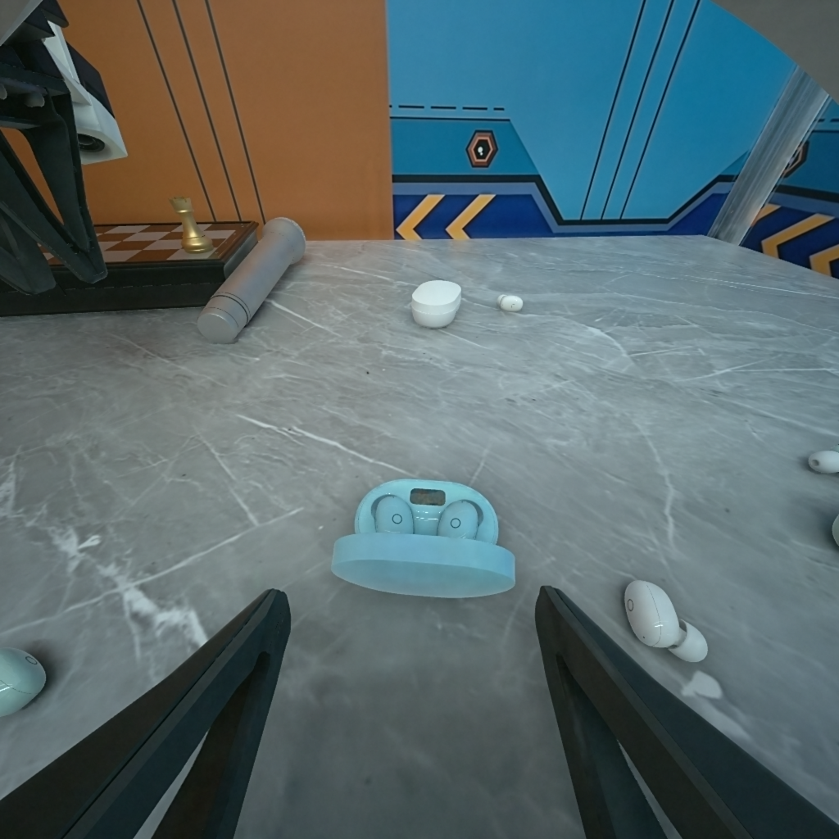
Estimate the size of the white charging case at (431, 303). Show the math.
Real span ≈ 4.3 cm
Edge pixels: (412, 301), (458, 306)
Apparent span = √((458 − 412)² + (306 − 301)²) = 46 px
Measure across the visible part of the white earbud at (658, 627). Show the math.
Real span ≈ 1.5 cm
Edge pixels: (642, 642), (675, 613)
Apparent span = √((675 − 642)² + (642 − 613)²) = 44 px
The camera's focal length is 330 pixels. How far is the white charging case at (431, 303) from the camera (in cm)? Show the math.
Distance from the camera = focal length × real span / apparent span = 330 × 4.3 / 46 = 30.8 cm
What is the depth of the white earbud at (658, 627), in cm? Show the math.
Distance from the camera = focal length × real span / apparent span = 330 × 1.5 / 44 = 11.2 cm
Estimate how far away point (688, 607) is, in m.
0.13
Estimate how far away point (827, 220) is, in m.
0.47
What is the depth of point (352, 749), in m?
0.10
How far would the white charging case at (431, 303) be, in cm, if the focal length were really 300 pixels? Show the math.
Distance from the camera = focal length × real span / apparent span = 300 × 4.3 / 46 = 28.0 cm
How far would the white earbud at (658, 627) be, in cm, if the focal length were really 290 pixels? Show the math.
Distance from the camera = focal length × real span / apparent span = 290 × 1.5 / 44 = 9.9 cm
